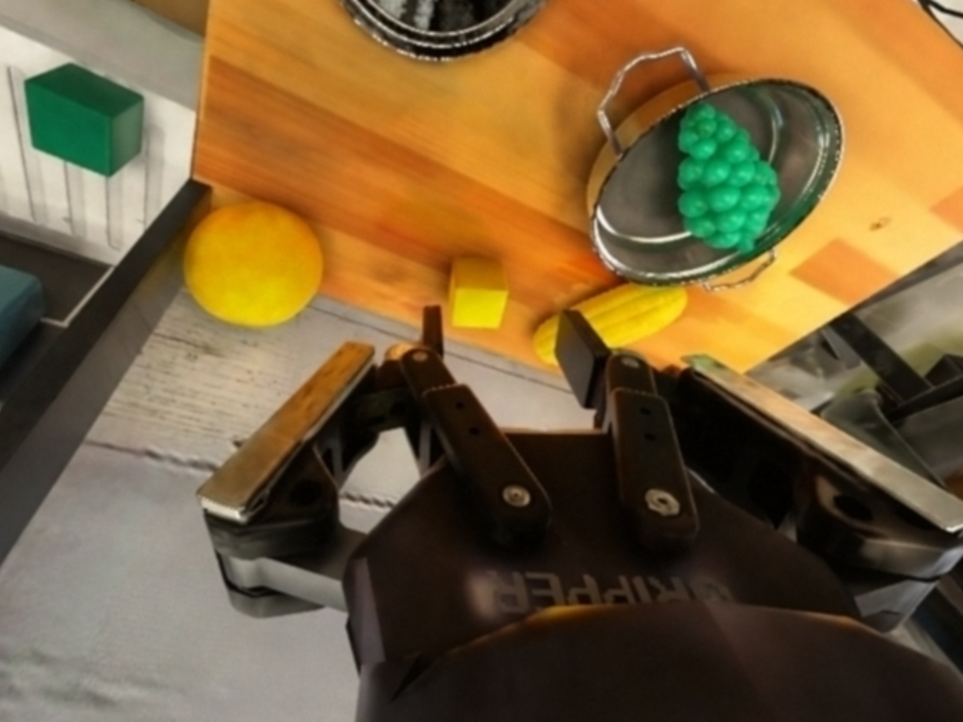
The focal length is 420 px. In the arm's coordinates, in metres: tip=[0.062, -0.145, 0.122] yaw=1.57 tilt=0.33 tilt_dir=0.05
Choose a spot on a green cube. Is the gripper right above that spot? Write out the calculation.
Green cube: at (111, 131)
Going straight down, the gripper lands at: (481, 219)
Error right in the picture: about -0.159 m
Error up in the picture: about 0.055 m
Picture right, in the arm's axes = (cos(yaw), sin(yaw)) = (cos(1.57), sin(1.57)) = (0.001, 1.000)
Picture up, in the arm's axes = (-sin(yaw), cos(yaw)) = (-1.000, 0.001)
Move = error right * picture right + error up * picture up = -0.159 * (0.001, 1.000) + 0.055 * (-1.000, 0.001) = (-0.055, -0.159) m
Target = tip + move = (0.062, -0.145) + (-0.055, -0.159) = (0.007, -0.304) m
Length of the move = sqrt((-0.055)^2 + (-0.159)^2) = 0.168 m
Lined up (within 0.02 m)? 0.168 >= 0.02, so no
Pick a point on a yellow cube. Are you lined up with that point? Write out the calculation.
Yellow cube: at (482, 308)
Going straight down, the gripper lands at: (481, 219)
Error right in the picture: about 0.002 m
Error up in the picture: about -0.040 m
Picture right, in the arm's axes = (cos(yaw), sin(yaw)) = (cos(1.57), sin(1.57)) = (0.001, 1.000)
Picture up, in the arm's axes = (-sin(yaw), cos(yaw)) = (-1.000, 0.001)
Move = error right * picture right + error up * picture up = 0.002 * (0.001, 1.000) + (-0.040) * (-1.000, 0.001) = (0.040, 0.002) m
Target = tip + move = (0.062, -0.145) + (0.040, 0.002) = (0.102, -0.143) m
Length of the move = sqrt(0.040^2 + 0.002^2) = 0.040 m
Lined up (within 0.02 m)? 0.040 >= 0.02, so no
